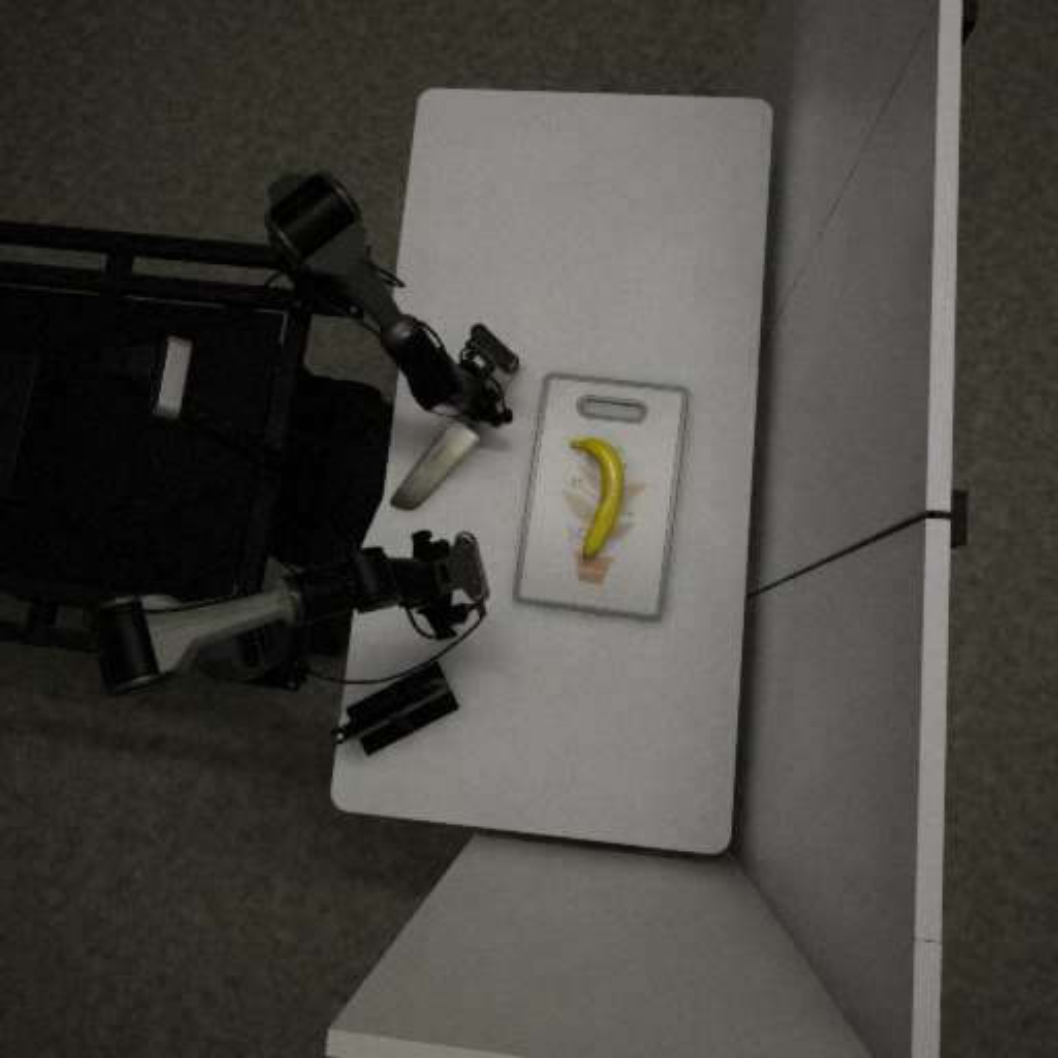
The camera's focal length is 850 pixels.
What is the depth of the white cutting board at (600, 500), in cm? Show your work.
True size ≈ 36.8 cm
Edges: (586, 613), (615, 380)
Size in the image = sqrt((615 - 586)^2 + (613 - 380)^2) = 235 px
Depth = focal length * true size / size in the image = 850 * 36.8 / 235 = 133.1 cm
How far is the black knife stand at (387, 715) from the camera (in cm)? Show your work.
True size ≈ 18.4 cm
Edges: (335, 743), (448, 684)
Size in the image = sqrt((448 - 335)^2 + (743 - 684)^2) = 127 px
Depth = focal length * true size / size in the image = 850 * 18.4 / 127 = 123.1 cm
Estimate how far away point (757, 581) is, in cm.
132.9
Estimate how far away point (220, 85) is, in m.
2.352
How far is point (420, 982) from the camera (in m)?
0.715
